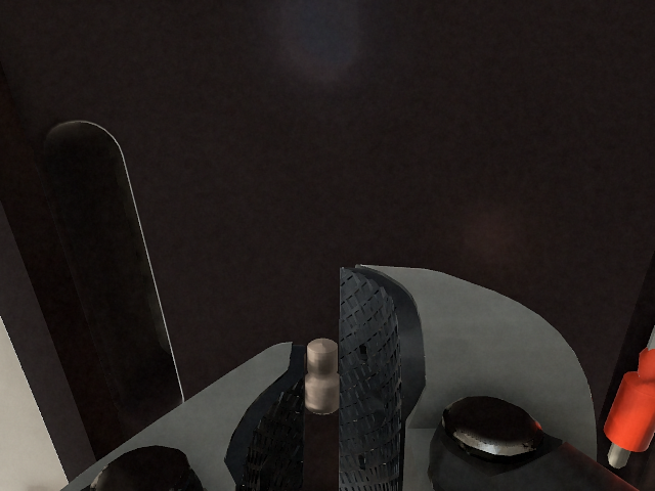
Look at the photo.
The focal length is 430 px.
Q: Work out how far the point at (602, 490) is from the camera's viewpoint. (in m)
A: The point at (602, 490) sits about 0.028 meters away.
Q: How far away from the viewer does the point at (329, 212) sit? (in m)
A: Close to 0.116 meters.
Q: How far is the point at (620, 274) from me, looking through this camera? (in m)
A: Around 0.123 meters.
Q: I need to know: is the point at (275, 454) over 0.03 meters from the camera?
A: Yes
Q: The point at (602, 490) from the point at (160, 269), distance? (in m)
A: approx 0.114 meters
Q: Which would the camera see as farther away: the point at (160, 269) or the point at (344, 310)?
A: It would be the point at (160, 269).
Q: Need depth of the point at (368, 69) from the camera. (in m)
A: Somewhere near 0.102 meters.
